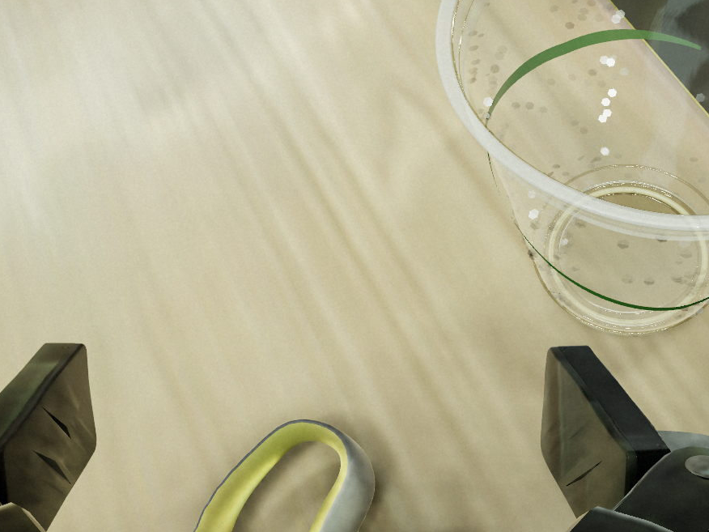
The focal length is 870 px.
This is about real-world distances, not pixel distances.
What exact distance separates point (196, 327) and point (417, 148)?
98 millimetres

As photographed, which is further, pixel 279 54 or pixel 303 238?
pixel 279 54

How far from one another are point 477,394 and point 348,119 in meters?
0.112

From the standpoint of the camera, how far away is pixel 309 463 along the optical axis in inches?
10.37

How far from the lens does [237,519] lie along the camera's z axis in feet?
0.854

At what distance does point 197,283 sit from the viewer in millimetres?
297

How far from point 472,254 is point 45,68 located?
0.195m

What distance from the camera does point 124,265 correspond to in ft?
1.004

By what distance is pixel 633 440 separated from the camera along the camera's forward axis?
4.74 inches

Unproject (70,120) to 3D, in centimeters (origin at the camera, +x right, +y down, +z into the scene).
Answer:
(-11.2, -5.7, 33.9)

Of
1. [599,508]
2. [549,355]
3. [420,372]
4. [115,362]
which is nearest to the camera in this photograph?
[599,508]

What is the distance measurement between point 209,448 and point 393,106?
0.135 m

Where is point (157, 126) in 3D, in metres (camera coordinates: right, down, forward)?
(-0.075, -0.053, 0.330)

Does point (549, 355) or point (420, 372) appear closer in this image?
point (549, 355)

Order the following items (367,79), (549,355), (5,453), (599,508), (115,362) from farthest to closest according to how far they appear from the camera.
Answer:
(367,79)
(115,362)
(549,355)
(5,453)
(599,508)

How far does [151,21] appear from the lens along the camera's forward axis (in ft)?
1.161

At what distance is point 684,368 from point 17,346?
0.217m

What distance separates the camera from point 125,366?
28.9cm

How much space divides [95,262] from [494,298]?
14.1cm

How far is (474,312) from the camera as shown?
274mm

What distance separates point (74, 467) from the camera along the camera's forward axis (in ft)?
0.479

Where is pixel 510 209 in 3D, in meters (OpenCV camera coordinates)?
(0.051, -0.019, 0.287)

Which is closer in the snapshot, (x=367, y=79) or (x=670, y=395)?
(x=670, y=395)
